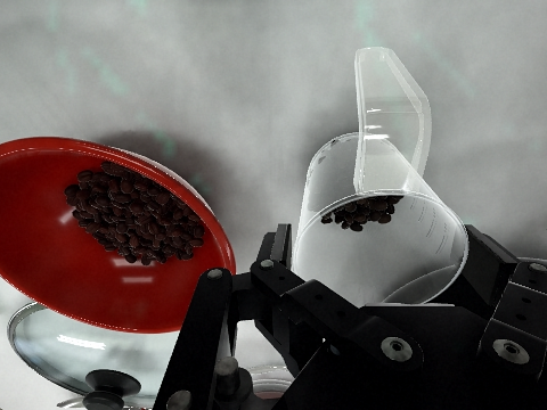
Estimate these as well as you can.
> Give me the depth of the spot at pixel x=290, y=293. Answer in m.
about 0.093 m
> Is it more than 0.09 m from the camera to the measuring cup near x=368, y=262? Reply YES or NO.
YES
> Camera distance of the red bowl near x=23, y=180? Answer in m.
about 0.197 m
